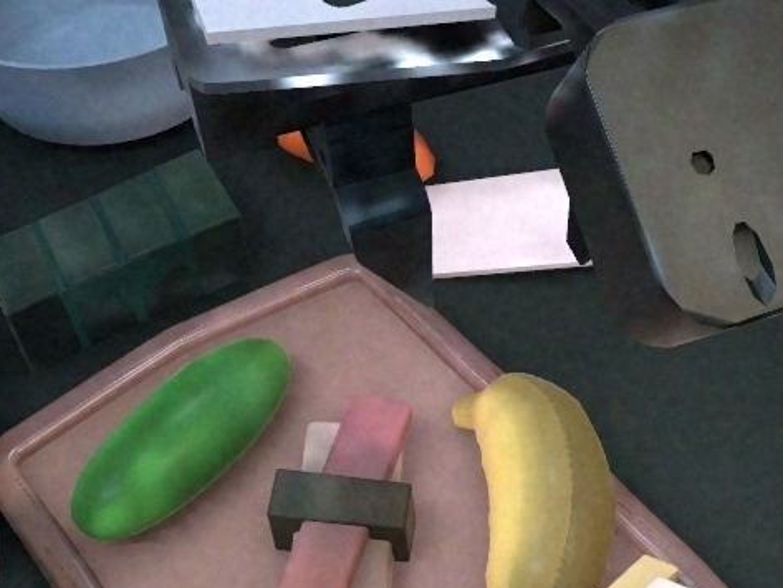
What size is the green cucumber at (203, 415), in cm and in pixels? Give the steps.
Real span ~ 8.3 cm
Edges: (86, 533), (276, 343)
Apparent span = sqrt((276 - 86)**2 + (533 - 343)**2) = 269 px
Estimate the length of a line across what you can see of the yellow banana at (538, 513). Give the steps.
Real span ~ 3.8 cm
Edges: (488, 522), (615, 500)
Apparent span = sqrt((615 - 488)**2 + (522 - 500)**2) = 129 px
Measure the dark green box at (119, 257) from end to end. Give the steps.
Real span ~ 8.5 cm
Edges: (3, 310), (234, 205)
Apparent span = sqrt((234 - 3)**2 + (310 - 205)**2) = 254 px
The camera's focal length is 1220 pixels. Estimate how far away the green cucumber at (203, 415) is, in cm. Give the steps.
Depth = focal length * real span / apparent span = 1220 * 8.3 / 269 = 37.6 cm
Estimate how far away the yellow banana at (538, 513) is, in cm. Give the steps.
Depth = focal length * real span / apparent span = 1220 * 3.8 / 129 = 35.9 cm
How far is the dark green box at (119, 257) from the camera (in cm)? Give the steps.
Depth = focal length * real span / apparent span = 1220 * 8.5 / 254 = 40.8 cm
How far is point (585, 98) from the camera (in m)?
0.184
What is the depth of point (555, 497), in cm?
34.7
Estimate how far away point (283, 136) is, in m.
0.479
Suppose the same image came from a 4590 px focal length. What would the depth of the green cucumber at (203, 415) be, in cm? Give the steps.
Depth = focal length * real span / apparent span = 4590 * 8.3 / 269 = 141.6 cm
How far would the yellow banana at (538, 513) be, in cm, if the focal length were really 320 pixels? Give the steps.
Depth = focal length * real span / apparent span = 320 * 3.8 / 129 = 9.4 cm
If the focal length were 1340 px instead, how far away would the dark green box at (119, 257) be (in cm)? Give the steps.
Depth = focal length * real span / apparent span = 1340 * 8.5 / 254 = 44.8 cm
